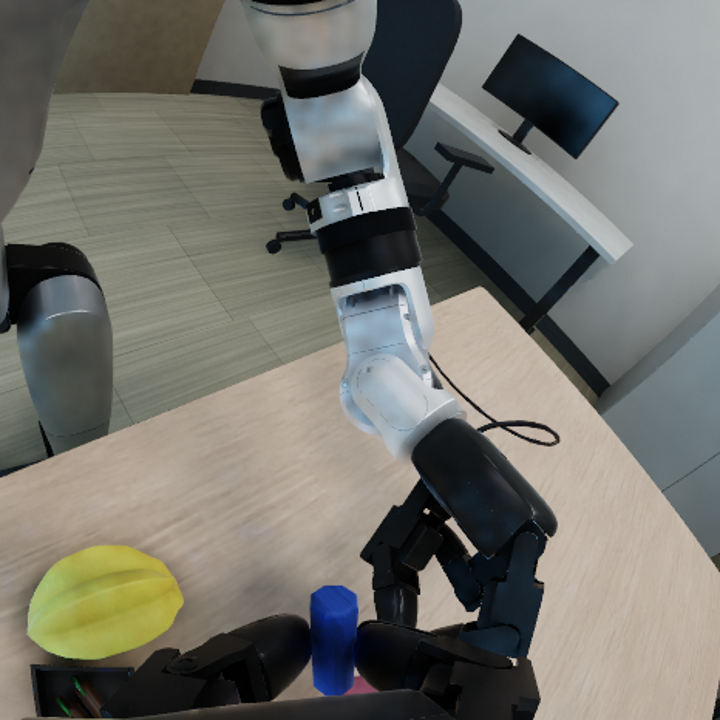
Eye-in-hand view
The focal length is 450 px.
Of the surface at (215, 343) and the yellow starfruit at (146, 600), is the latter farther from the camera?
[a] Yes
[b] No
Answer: [b]
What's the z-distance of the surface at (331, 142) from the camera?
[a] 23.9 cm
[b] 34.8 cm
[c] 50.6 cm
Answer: [a]
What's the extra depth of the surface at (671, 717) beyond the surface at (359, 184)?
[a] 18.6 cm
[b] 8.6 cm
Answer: [b]
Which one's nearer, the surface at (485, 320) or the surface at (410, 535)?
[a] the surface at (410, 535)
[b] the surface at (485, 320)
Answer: [a]
